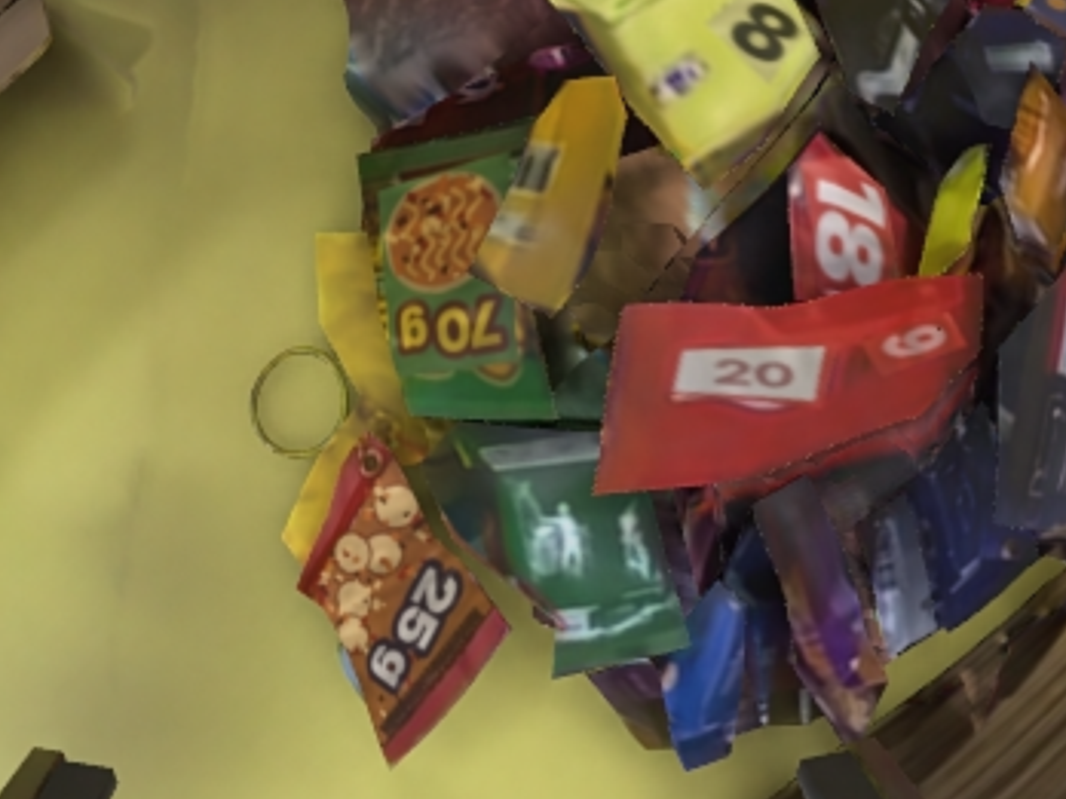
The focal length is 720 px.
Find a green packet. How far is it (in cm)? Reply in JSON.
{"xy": [589, 595], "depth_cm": 13.8}
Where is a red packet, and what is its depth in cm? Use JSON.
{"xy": [874, 347], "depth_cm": 10.4}
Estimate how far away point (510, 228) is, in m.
0.105
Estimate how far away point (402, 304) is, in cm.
15.1
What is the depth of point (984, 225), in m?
0.109
